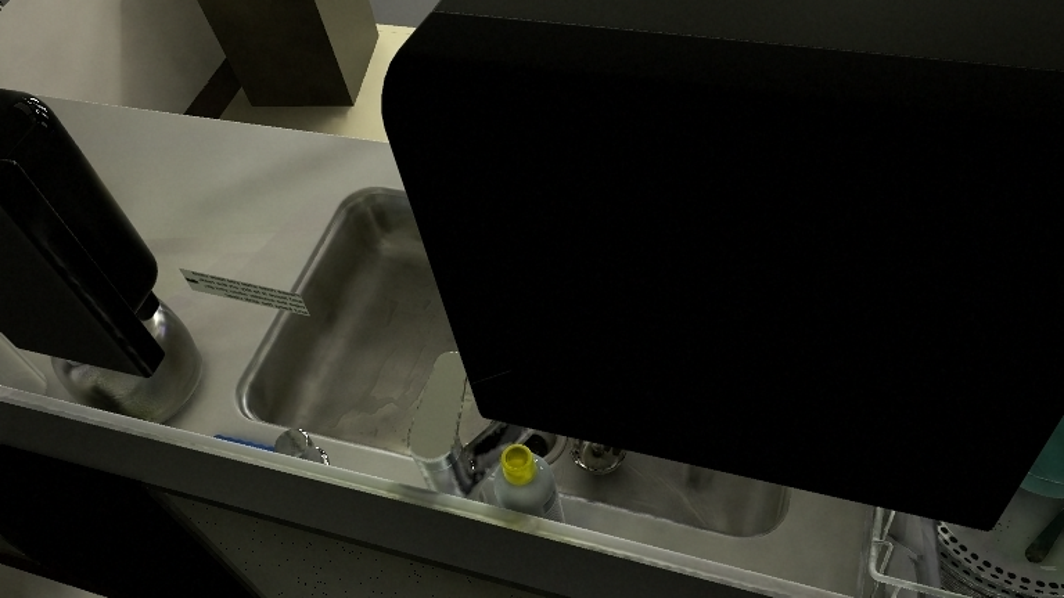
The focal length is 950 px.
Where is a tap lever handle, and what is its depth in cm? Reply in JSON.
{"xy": [427, 446], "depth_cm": 98.3}
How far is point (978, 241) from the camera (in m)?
0.451
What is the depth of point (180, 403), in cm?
125.5
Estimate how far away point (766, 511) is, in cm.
120.7
